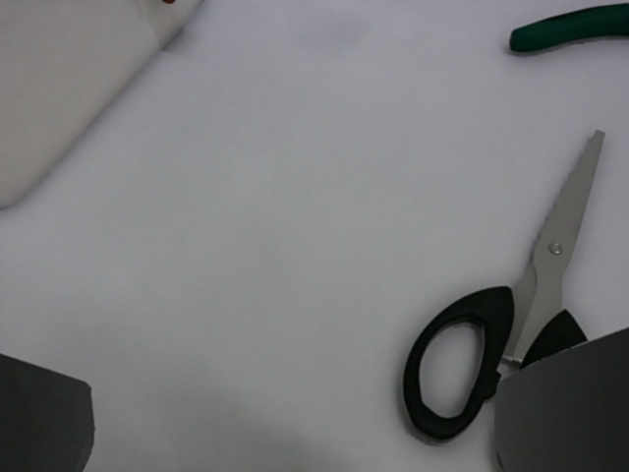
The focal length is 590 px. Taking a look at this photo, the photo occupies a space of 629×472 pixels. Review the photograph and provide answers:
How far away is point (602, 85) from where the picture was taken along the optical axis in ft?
0.95

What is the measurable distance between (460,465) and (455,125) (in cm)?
15.6

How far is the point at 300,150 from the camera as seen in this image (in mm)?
276

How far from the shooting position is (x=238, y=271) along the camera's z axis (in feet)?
0.79

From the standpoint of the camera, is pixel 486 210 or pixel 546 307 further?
pixel 486 210

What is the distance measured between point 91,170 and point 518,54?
8.73 inches

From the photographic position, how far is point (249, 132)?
0.934ft

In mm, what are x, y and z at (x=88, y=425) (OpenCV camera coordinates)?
(-40, 33, 104)

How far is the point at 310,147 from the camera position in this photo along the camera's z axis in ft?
0.91

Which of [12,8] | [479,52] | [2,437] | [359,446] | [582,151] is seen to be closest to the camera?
[2,437]

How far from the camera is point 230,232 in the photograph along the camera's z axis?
0.825 ft

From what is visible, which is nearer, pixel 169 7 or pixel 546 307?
pixel 546 307

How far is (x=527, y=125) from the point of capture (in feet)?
0.91

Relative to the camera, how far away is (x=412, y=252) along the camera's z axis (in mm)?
241

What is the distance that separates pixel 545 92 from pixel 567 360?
0.24 meters

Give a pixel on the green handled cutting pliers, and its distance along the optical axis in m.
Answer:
[557, 27], 0.296 m

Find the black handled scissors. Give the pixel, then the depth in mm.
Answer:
(519, 323), 215 mm

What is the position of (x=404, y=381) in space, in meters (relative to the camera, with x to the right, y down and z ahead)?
(0.031, 0.049, 0.201)

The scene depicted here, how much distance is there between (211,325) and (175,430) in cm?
4.0
